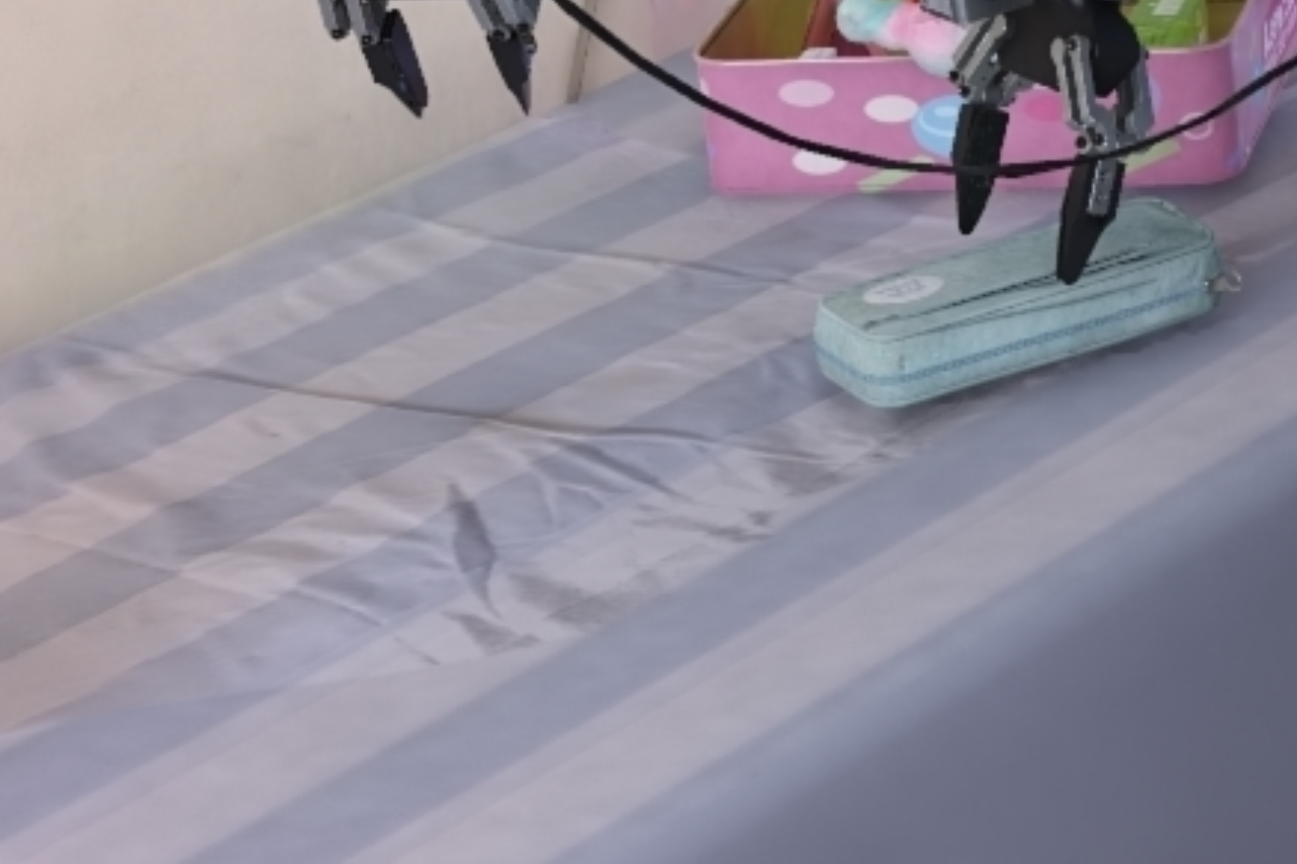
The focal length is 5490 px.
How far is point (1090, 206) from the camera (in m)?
2.455
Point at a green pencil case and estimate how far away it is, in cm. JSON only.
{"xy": [992, 316], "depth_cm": 248.0}
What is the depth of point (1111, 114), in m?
2.466
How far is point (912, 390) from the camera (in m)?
2.469
